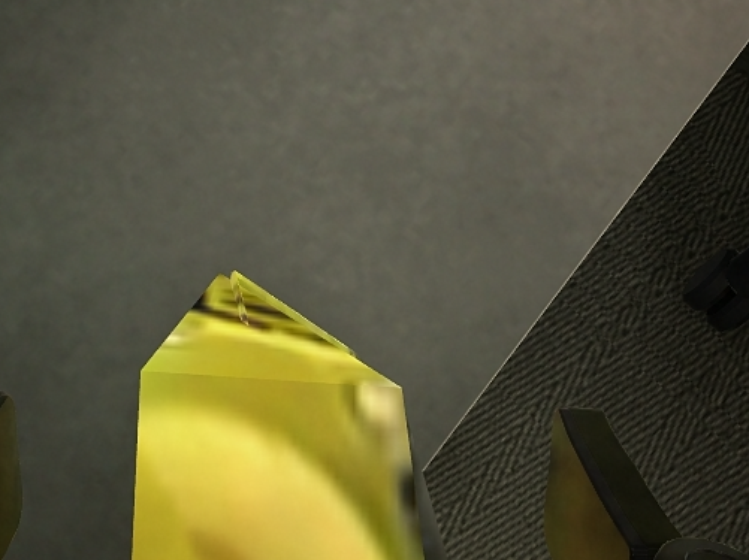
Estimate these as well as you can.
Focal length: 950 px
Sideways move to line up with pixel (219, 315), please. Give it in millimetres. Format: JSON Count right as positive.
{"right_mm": -11}
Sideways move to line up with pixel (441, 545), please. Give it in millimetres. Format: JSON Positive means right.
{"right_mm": 30}
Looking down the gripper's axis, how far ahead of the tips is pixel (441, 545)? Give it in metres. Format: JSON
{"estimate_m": 0.026}
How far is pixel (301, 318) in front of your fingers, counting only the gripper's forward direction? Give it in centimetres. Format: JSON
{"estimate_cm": 2.2}
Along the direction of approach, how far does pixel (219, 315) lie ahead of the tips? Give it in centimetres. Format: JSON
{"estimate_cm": 1.1}
